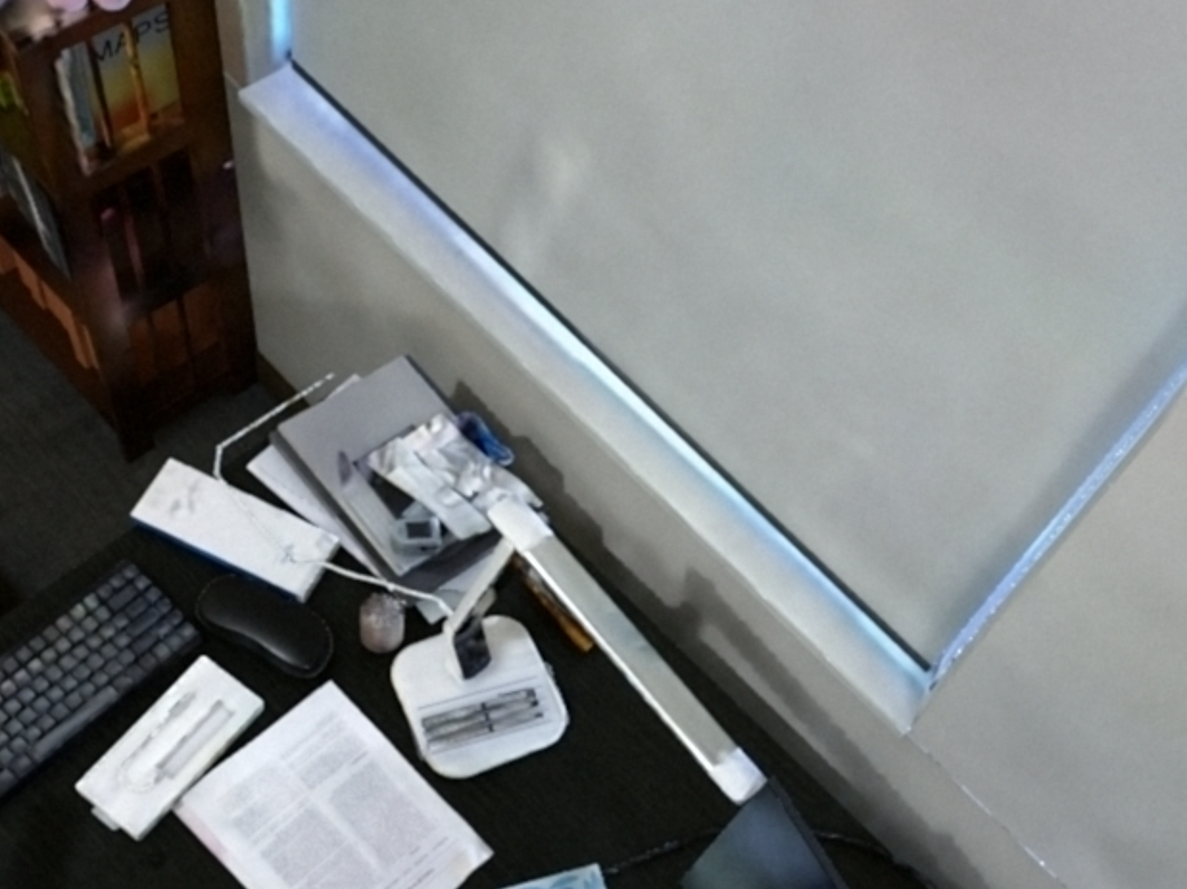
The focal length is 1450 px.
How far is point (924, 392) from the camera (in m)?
1.44
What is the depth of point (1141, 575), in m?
1.26
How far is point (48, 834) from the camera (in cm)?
159.4
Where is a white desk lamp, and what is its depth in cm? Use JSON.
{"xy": [496, 642], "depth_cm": 174.0}
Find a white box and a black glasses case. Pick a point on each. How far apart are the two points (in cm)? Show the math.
White box: at (171, 755), depth ≈ 164.4 cm
Black glasses case: at (229, 619), depth ≈ 168.1 cm
Difference across the image ≈ 16.5 cm
Depth difference = 168.1 − 164.4 = 3.7 cm
Straight-line distance = √(difference across the image² + depth difference²) = √(16.5² + 3.7²) = 16.9 cm
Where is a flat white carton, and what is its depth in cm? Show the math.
Location: (204, 500)
Edge pixels: (149, 488), (322, 572)
Apparent size = √((322 − 149)² + (572 − 488)²) = 192 px
Actual size ≈ 24.2 cm
Distance = focal length × actual size / apparent size = 1450 × 24.2 / 192 = 182.8 cm
